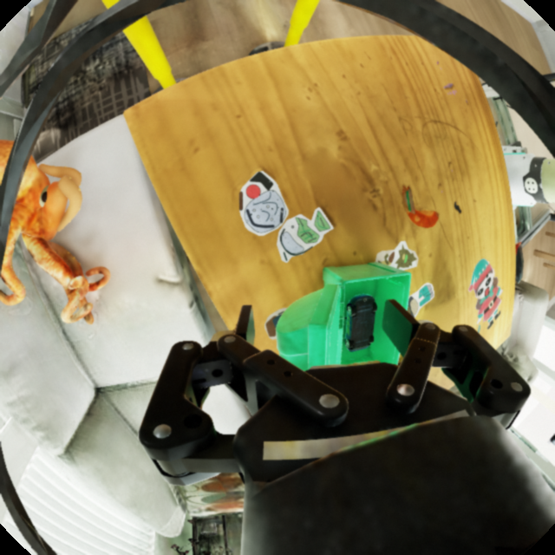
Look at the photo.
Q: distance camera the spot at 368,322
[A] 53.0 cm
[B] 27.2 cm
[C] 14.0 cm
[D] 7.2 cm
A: [B]
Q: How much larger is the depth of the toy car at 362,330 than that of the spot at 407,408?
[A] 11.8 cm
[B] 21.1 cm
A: [B]
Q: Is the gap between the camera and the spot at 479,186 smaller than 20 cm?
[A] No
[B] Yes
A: [A]
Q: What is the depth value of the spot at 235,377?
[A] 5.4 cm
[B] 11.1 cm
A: [B]
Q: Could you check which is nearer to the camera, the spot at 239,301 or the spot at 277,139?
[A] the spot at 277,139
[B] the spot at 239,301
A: [A]
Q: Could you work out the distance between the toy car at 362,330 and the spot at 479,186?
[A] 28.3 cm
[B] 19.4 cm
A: [A]
